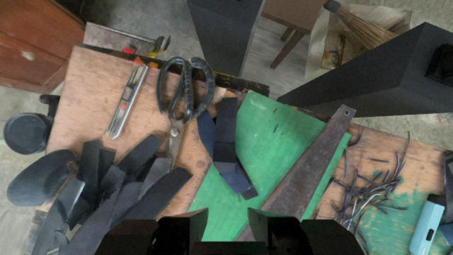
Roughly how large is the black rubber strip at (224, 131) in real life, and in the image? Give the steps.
True span ≈ 14.3 cm
Edges: (223, 172), (226, 97)
Span in the image = √((226 − 223)² + (172 − 97)²) = 75 px
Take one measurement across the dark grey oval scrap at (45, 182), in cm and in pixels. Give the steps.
True span ≈ 6.9 cm
Edges: (32, 163), (55, 196)
Span in the image = √((55 − 32)² + (196 − 163)²) = 40 px
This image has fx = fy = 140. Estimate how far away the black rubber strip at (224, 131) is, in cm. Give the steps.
Distance = focal length × true span / span in the image = 140 × 14.3 / 75 = 26.7 cm
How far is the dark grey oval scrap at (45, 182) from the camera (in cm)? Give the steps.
Distance = focal length × true span / span in the image = 140 × 6.9 / 40 = 24.1 cm
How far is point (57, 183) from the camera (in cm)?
24.5
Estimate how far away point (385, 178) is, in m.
0.277
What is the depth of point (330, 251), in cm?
9.1
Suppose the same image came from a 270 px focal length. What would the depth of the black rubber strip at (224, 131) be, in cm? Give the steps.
Distance = focal length × true span / span in the image = 270 × 14.3 / 75 = 51.5 cm
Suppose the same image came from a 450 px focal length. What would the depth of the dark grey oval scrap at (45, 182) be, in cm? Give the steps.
Distance = focal length × true span / span in the image = 450 × 6.9 / 40 = 77.6 cm
